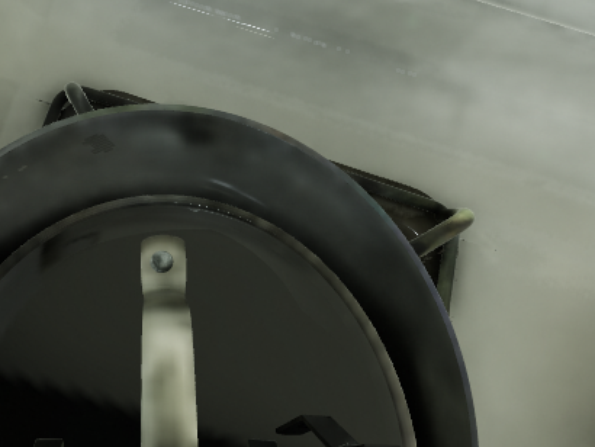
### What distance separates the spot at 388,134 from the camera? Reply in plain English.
Estimated at 11.8 inches.

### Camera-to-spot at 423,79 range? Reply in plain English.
I'd estimate 11.5 inches.

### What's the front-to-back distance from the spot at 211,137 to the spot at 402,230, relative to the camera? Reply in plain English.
Close to 4.1 inches.

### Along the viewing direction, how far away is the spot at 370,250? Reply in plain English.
The camera is 8.5 inches from the spot at 370,250.

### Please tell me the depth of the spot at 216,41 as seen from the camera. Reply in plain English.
10.6 inches from the camera.

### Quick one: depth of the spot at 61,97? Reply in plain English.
Maybe 9.5 inches.

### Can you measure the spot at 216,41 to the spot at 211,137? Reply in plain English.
Estimated: 3.8 inches.

